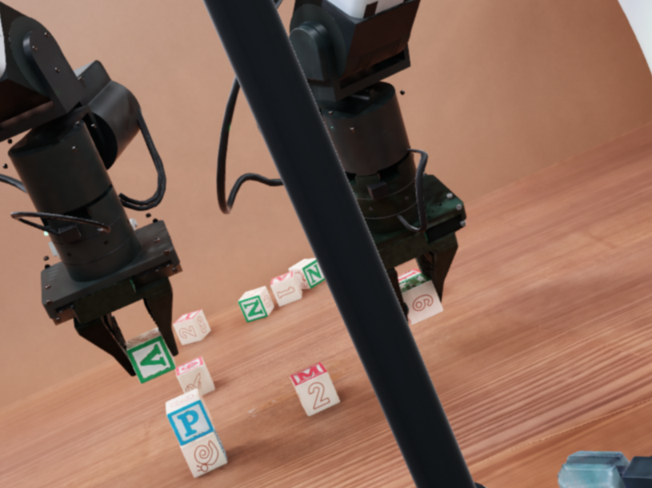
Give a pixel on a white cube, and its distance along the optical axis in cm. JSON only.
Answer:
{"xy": [427, 297], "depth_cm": 76.2}

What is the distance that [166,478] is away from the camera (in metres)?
0.758

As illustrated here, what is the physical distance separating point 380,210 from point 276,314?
0.423 meters

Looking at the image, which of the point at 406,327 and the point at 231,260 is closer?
the point at 406,327

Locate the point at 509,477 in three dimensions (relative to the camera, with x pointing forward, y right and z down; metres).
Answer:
(0.565, 0.112, 0.143)

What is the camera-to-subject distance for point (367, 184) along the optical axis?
2.246 feet

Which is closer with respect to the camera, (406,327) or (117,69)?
(406,327)

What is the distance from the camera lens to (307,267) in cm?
113.4

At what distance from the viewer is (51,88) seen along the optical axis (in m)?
0.589

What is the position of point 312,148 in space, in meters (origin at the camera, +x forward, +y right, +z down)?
(0.350, -0.005, -0.037)

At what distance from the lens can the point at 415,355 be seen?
1.261 feet

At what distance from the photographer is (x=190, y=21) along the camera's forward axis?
3.733 ft

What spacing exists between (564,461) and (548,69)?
790mm

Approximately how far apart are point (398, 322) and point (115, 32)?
2.799ft

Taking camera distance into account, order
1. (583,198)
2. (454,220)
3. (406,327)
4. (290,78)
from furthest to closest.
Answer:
(583,198), (454,220), (406,327), (290,78)

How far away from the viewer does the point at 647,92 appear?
1.272 meters

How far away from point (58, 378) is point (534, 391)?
721 millimetres

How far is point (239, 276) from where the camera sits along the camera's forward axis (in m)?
1.202
